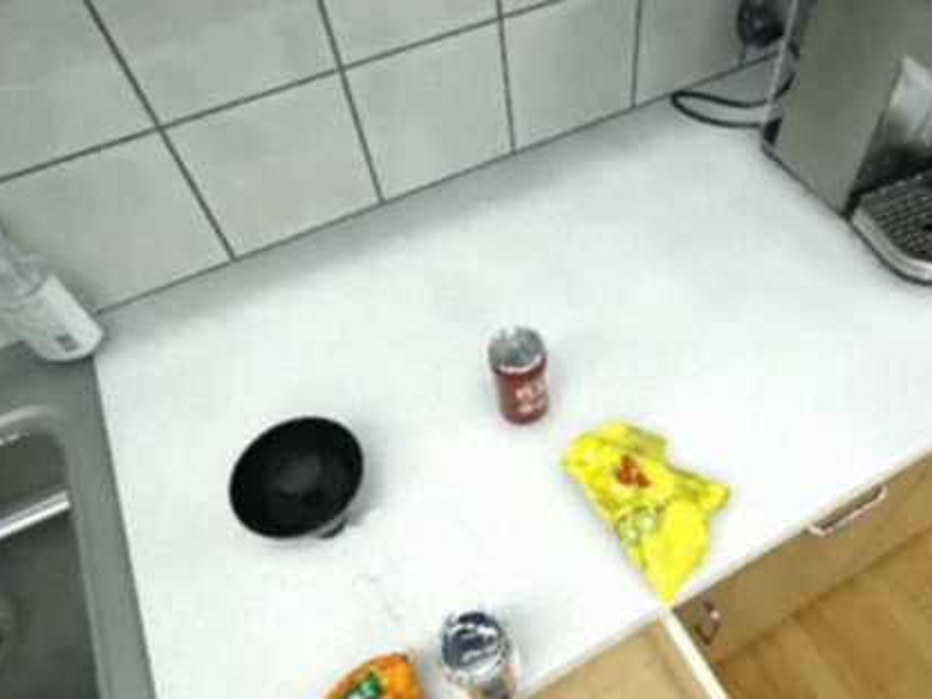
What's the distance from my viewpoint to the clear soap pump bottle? 79.1cm
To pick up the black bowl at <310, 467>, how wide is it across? 12.5cm
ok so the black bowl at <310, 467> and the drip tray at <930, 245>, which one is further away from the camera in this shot the drip tray
